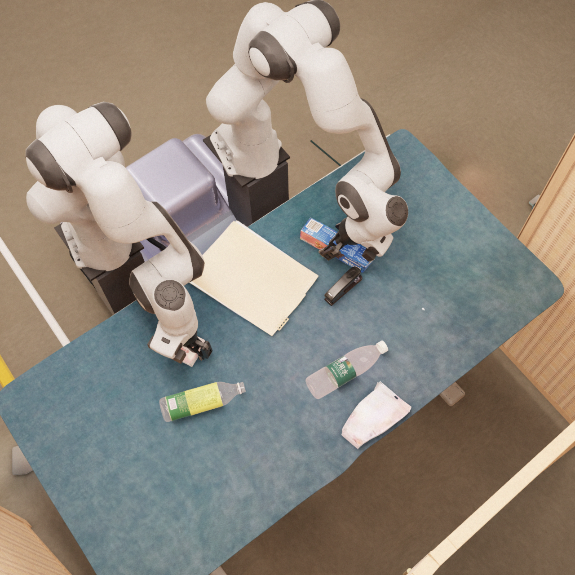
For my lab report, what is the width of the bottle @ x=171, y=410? About 6 cm across.
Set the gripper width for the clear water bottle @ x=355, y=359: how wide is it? 6 cm wide.
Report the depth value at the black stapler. About 213 cm.
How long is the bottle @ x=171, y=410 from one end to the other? I'd put the bottle @ x=171, y=410 at 21 cm.
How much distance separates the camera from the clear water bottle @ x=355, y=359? The camera is 202 cm from the clear water bottle @ x=355, y=359.
